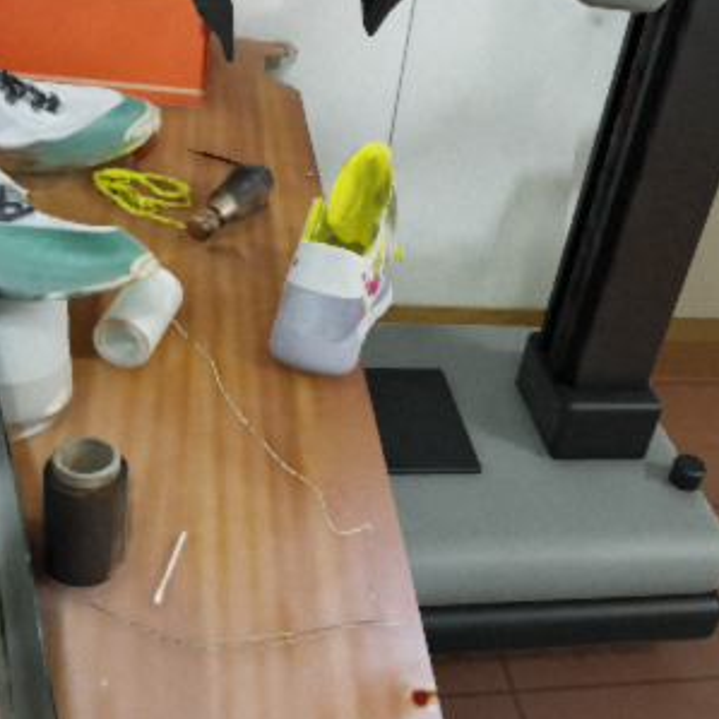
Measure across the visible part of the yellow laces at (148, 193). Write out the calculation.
True size ≈ 9.5 cm
Endpoints: (91, 175), (189, 207)
Size in the image = √((189 - 91)² + (207 - 175)²) = 103 px
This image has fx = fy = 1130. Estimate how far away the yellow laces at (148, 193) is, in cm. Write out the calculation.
Distance from the camera = focal length × true size / size in the image = 1130 × 9.5 / 103 = 104.2 cm
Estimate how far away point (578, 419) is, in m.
1.311
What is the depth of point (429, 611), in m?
1.227
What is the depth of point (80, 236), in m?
0.665
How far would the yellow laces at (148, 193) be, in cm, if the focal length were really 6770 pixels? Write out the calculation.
Distance from the camera = focal length × true size / size in the image = 6770 × 9.5 / 103 = 624.4 cm
